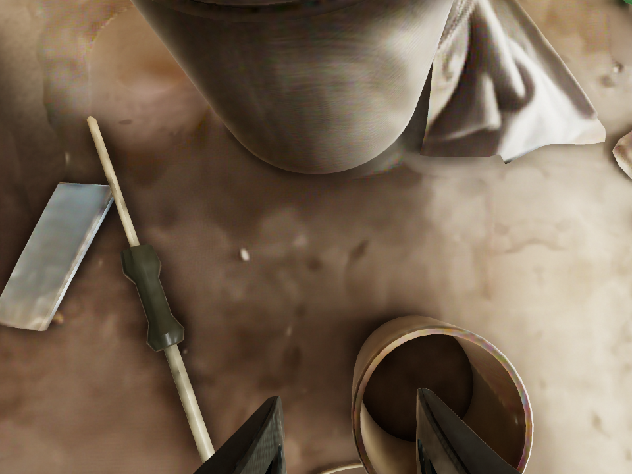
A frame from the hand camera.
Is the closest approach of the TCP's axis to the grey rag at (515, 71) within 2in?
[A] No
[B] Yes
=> A
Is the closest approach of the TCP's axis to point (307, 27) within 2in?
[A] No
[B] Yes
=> A
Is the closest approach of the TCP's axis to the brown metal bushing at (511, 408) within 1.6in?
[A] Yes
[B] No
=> B
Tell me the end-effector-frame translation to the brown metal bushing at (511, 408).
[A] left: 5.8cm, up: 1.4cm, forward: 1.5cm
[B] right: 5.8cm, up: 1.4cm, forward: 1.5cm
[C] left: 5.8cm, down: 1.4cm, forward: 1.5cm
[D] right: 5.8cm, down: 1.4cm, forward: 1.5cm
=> D
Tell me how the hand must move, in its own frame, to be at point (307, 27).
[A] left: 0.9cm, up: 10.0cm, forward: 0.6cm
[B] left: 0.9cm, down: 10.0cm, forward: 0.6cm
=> A
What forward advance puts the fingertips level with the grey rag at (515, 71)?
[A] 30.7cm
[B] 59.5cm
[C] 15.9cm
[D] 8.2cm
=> D
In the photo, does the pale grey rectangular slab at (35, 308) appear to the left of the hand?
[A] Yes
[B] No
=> A
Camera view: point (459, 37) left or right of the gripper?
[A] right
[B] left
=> A
